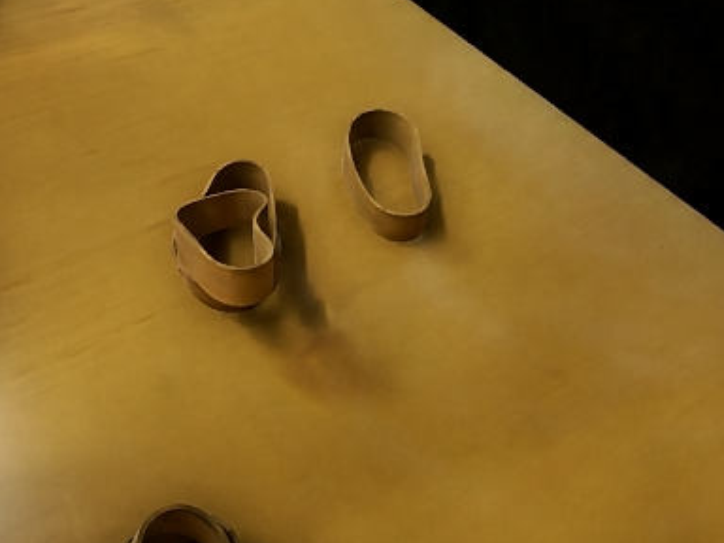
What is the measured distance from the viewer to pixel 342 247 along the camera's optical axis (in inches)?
6.77

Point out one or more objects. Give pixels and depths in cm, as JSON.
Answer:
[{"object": "brown rubber band", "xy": [374, 215], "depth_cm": 17.2}]

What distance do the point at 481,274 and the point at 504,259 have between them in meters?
0.011

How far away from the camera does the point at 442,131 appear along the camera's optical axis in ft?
0.703

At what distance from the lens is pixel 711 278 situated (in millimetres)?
185

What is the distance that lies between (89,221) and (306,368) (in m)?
0.087

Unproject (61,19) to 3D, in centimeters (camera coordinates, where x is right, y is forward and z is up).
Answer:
(-13.3, 23.0, 11.0)

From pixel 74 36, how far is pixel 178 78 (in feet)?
0.177

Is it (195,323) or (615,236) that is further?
(615,236)

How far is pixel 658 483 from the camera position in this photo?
13.8 centimetres

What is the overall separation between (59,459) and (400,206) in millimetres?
129

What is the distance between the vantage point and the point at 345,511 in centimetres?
12.2

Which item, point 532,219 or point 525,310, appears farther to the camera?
point 532,219

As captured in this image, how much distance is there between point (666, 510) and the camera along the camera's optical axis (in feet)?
0.441

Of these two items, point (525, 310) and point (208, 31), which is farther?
point (208, 31)

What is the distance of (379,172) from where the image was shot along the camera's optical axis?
19.6 cm

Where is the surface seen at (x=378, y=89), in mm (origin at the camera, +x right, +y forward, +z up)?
(5, 226, 73)

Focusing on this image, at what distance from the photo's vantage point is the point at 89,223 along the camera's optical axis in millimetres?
164
